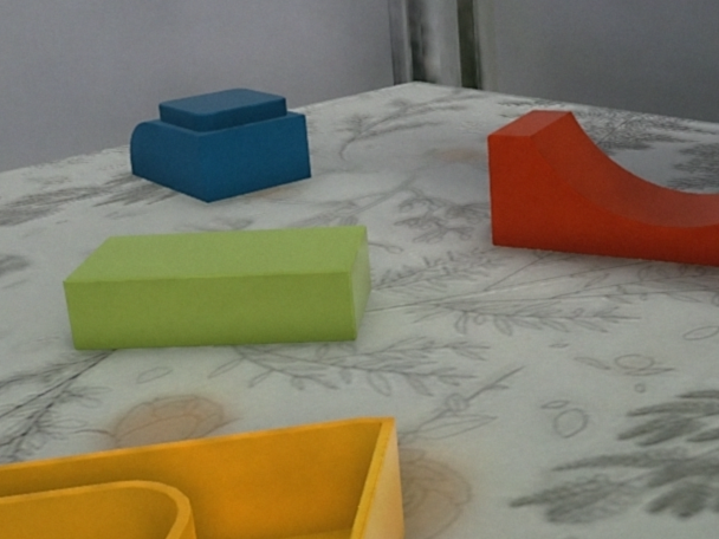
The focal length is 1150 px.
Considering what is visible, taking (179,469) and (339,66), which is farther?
(339,66)

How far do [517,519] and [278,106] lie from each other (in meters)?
0.180

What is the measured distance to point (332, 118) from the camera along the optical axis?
1.255 ft

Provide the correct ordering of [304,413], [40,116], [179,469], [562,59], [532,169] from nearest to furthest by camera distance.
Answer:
[179,469], [304,413], [532,169], [40,116], [562,59]

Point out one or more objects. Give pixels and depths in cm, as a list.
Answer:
- green block [133, 284]: 20.1 cm
- blue block [206, 144]: 28.9 cm

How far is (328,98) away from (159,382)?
0.852 ft

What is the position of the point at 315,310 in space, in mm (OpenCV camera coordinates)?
(-8, 7, 198)

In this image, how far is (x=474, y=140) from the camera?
33.8 cm

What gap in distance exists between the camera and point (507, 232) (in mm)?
239

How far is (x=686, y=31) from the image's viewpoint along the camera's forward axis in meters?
0.374

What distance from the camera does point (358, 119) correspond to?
378 mm

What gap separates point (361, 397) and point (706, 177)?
0.138m

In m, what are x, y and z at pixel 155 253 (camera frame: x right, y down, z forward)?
(-0.037, -0.003, 0.212)

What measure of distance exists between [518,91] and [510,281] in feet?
0.773

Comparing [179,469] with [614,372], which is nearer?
[179,469]

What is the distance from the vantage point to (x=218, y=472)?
0.444ft

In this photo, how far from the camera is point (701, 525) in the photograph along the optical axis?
0.451ft

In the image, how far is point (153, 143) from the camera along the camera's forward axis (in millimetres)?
311
